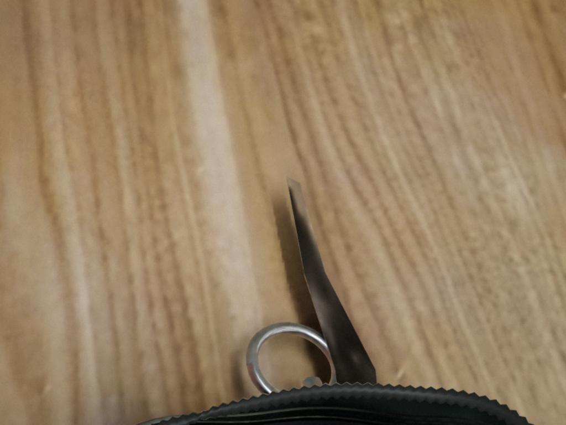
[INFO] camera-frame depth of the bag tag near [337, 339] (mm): 311
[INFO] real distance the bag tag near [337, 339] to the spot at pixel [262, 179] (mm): 82
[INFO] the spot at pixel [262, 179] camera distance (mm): 372
